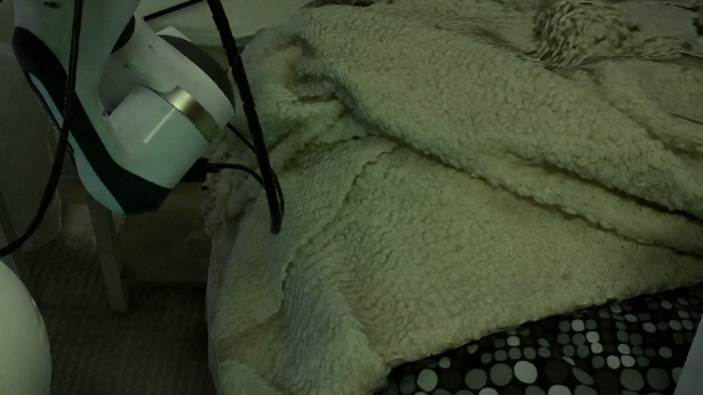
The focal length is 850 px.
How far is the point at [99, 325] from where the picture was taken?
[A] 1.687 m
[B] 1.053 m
A
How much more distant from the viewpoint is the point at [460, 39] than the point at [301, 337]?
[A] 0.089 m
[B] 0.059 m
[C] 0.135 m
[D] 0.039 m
C
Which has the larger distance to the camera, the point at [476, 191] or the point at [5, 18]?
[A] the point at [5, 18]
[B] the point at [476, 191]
A
